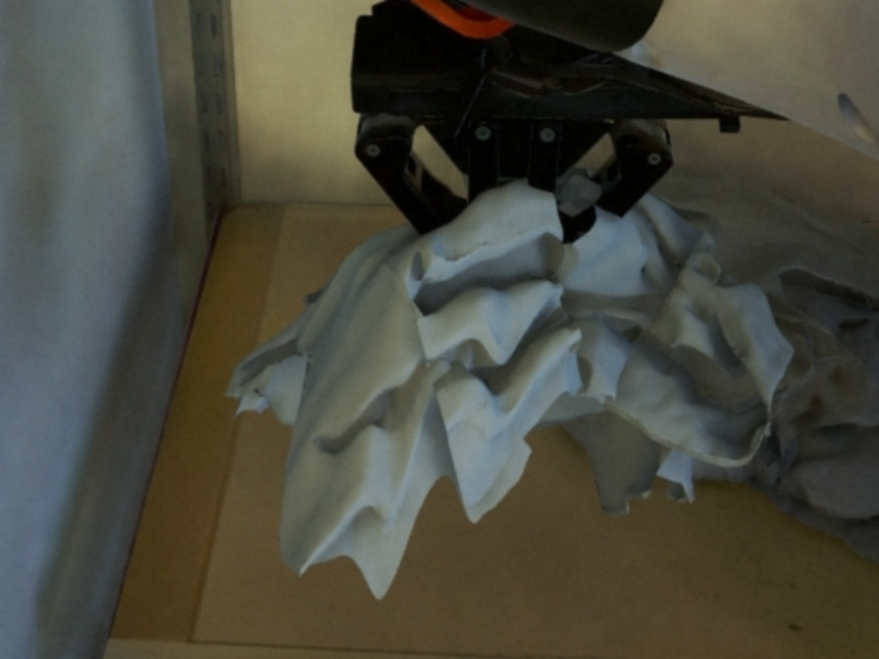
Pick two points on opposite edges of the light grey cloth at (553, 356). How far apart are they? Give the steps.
Real span ≈ 21.3 cm
Edge pixels: (290, 447), (758, 286)
Apparent span = √((758 − 290)² + (447 − 286)²) = 495 px
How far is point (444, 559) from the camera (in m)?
0.924
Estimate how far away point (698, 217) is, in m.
0.731
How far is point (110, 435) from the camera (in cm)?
107.7
